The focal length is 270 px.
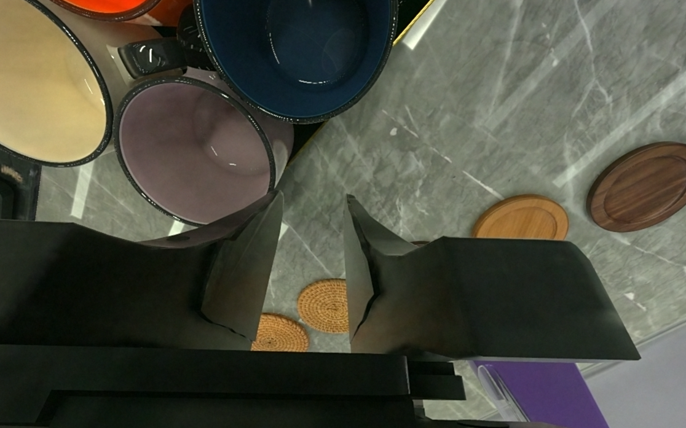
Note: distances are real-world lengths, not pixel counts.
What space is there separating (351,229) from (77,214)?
33.1 centimetres

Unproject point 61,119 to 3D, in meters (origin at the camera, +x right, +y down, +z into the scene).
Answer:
(-0.194, -0.066, 0.179)

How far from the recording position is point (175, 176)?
0.185 meters

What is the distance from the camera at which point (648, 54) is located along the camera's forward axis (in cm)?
19.4

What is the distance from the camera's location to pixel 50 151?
0.523ft

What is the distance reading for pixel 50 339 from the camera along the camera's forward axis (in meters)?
0.031

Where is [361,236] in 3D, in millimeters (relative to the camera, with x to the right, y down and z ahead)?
(6, 7, 89)

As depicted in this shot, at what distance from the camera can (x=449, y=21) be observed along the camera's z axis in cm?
18.6

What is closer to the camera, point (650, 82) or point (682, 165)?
point (650, 82)

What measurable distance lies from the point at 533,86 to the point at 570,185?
0.349ft

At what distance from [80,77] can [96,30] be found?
98mm

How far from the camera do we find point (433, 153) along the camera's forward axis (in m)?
0.237

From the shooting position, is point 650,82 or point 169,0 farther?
point 650,82

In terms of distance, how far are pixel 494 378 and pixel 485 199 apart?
0.203m

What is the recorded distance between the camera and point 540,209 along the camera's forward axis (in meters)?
0.257

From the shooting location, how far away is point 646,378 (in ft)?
1.235

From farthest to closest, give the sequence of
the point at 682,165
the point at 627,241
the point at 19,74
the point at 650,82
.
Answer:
the point at 627,241 > the point at 682,165 > the point at 650,82 > the point at 19,74
